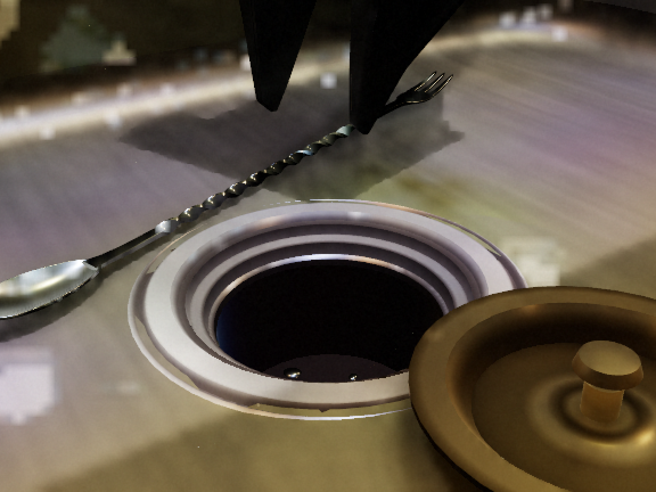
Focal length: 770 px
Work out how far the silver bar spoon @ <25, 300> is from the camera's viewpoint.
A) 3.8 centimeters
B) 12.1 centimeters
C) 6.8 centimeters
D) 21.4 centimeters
D) 21.4 centimeters
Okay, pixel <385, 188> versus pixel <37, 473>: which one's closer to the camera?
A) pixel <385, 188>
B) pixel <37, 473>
B) pixel <37, 473>
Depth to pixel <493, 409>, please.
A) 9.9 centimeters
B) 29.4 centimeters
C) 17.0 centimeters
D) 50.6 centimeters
C) 17.0 centimeters
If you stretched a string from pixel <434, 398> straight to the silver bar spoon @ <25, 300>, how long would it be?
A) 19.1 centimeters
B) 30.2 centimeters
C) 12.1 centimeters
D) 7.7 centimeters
C) 12.1 centimeters
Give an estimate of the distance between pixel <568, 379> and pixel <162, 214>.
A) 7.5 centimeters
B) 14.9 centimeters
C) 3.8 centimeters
B) 14.9 centimeters
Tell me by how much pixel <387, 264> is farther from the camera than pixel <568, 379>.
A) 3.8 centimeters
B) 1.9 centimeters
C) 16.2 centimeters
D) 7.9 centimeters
D) 7.9 centimeters
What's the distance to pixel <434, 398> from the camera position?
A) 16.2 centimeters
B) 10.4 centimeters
A) 16.2 centimeters
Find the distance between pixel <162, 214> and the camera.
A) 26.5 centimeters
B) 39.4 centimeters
A) 26.5 centimeters
